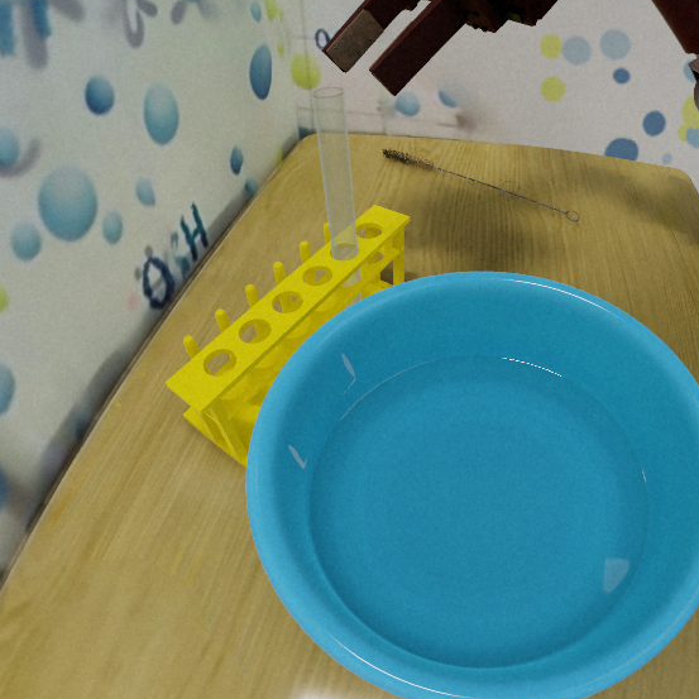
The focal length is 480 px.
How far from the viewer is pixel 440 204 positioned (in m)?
0.53

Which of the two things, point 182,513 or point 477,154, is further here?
point 477,154

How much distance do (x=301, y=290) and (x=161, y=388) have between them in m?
0.16

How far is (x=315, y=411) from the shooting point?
295 millimetres

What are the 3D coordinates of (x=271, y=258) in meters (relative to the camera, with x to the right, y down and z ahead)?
(-0.081, -0.094, 0.486)

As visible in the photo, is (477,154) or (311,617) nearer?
(311,617)

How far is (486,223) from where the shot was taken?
49.9 cm

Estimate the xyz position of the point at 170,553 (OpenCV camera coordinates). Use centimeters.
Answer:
(-11.9, 14.0, 29.0)

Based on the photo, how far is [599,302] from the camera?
29.0cm

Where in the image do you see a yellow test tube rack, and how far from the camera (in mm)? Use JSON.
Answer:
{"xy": [243, 386], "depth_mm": 372}

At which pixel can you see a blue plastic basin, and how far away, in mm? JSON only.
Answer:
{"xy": [386, 480], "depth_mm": 299}

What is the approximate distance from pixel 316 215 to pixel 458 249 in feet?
0.55

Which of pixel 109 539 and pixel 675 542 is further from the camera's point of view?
pixel 109 539

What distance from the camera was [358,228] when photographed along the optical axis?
37.2 cm

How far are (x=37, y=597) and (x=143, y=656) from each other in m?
0.10

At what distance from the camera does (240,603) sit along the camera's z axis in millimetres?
268

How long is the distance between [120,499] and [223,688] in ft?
0.51

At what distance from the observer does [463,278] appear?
317mm

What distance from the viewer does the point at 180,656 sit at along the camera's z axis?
9.59 inches
